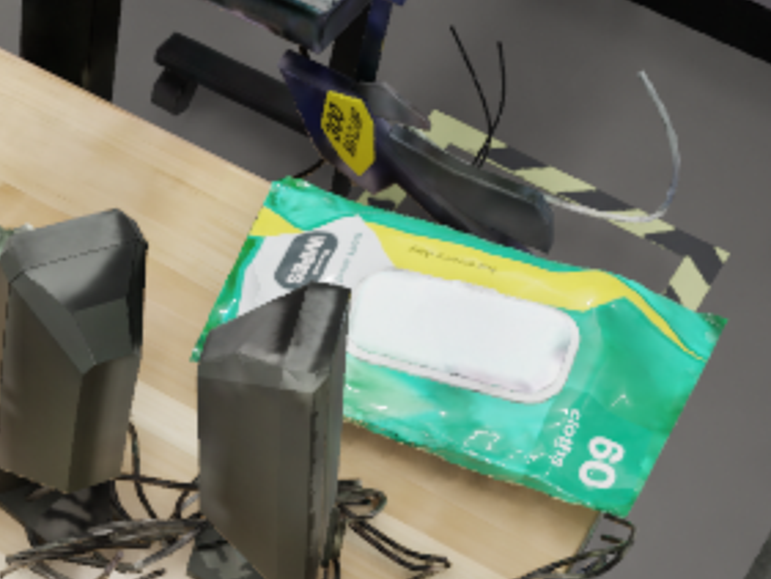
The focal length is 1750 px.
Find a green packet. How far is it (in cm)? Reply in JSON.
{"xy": [580, 421], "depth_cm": 87.8}
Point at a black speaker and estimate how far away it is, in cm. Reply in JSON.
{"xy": [45, 429], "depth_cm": 76.7}
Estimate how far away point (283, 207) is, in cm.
97.4
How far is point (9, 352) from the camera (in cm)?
74.8
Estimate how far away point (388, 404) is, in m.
0.891
